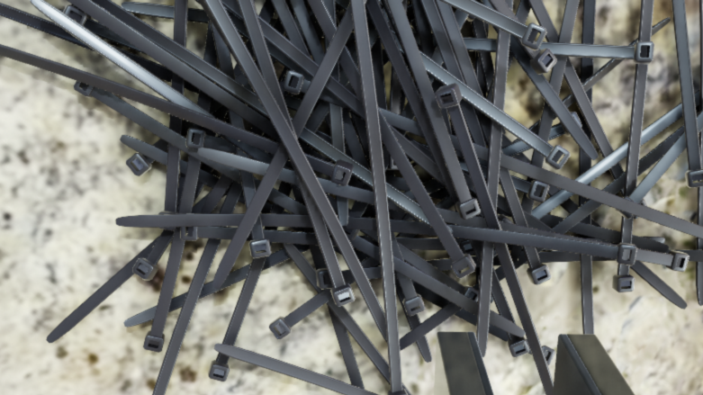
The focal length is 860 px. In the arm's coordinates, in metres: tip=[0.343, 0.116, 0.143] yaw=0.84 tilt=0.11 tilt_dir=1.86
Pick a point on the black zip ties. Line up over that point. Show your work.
Black zip ties: at (465, 117)
Going straight down, the gripper lands at: (417, 230)
Gap right in the image: about 0.015 m
Gap up in the image: about 0.043 m
Image right, in the arm's axes = (cos(yaw), sin(yaw)) = (cos(0.84), sin(0.84)) = (0.667, 0.745)
Image up, in the arm's axes = (-sin(yaw), cos(yaw)) = (-0.745, 0.667)
Move = gap right * image right + gap up * image up = 0.015 * (0.667, 0.745) + 0.043 * (-0.745, 0.667) = (-0.022, 0.040) m
Goal = tip + move = (0.343, 0.116) + (-0.022, 0.040) = (0.321, 0.156) m
Length of the move = sqrt((-0.022)^2 + 0.040^2) = 0.046 m
Lined up before moving (within 0.02 m)? 0.046 >= 0.02, so no
